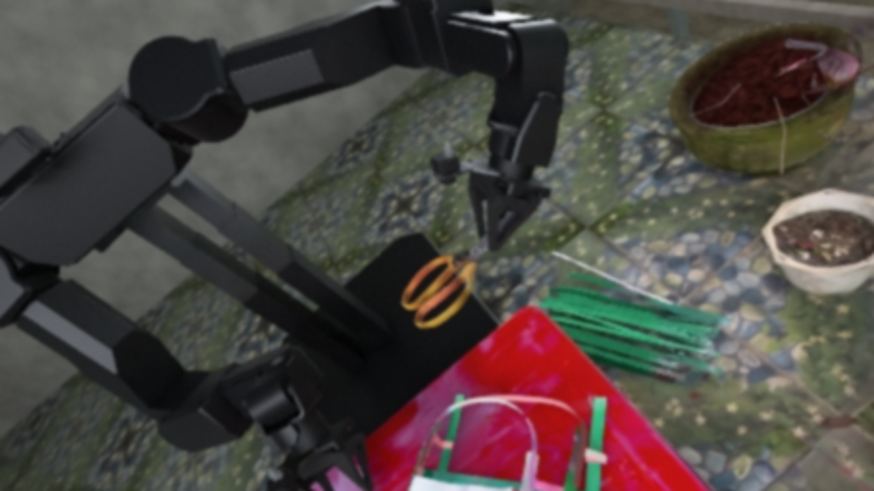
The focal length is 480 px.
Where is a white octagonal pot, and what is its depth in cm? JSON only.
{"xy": [797, 274], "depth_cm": 96.0}
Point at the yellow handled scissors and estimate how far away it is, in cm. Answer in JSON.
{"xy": [457, 258], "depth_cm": 63.1}
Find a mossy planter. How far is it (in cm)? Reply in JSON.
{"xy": [717, 112], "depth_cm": 126.4}
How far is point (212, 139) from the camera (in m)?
0.745
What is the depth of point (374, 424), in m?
1.110
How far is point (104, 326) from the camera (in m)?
0.742
